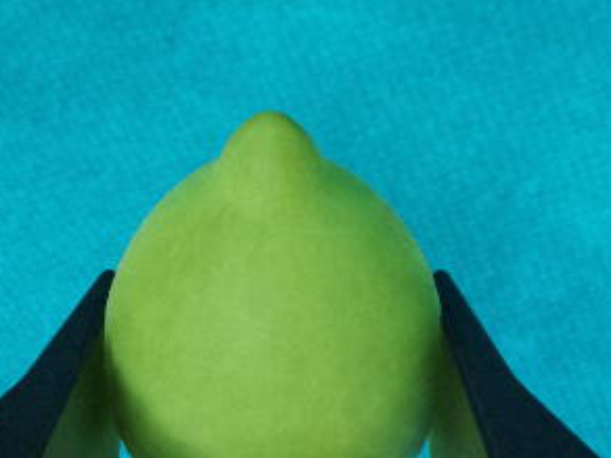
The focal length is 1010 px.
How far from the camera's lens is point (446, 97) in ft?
0.616

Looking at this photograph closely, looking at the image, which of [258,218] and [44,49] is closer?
[258,218]

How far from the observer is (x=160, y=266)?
121 millimetres

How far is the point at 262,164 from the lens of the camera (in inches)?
4.56

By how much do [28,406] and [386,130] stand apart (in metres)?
0.099

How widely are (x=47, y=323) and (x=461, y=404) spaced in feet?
0.429

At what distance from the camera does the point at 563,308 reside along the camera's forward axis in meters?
0.216

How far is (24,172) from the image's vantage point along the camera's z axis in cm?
20.3

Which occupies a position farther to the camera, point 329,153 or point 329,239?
point 329,153

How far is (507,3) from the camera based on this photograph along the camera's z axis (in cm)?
17.6

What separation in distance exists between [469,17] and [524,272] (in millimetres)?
60

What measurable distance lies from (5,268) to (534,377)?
0.392 ft

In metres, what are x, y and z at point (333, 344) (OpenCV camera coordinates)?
(0.003, 0.013, 0.117)

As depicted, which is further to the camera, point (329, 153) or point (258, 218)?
point (329, 153)

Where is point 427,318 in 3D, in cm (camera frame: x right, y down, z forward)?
(1.5, 1.1, 12.7)

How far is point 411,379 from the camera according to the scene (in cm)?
12.4

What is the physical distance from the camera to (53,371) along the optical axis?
0.121 metres
